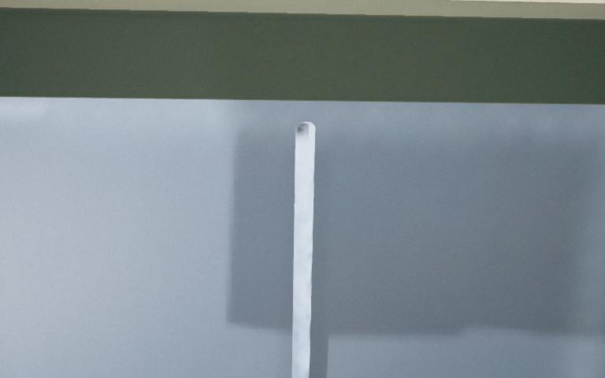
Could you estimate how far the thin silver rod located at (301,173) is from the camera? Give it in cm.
10.3 cm
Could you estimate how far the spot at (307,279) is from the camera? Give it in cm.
10.9 cm
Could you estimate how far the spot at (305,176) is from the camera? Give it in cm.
10.4 cm
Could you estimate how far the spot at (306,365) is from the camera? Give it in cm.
11.4 cm
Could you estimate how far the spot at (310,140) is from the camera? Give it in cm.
10.2 cm
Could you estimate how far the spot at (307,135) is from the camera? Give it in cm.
10.1 cm
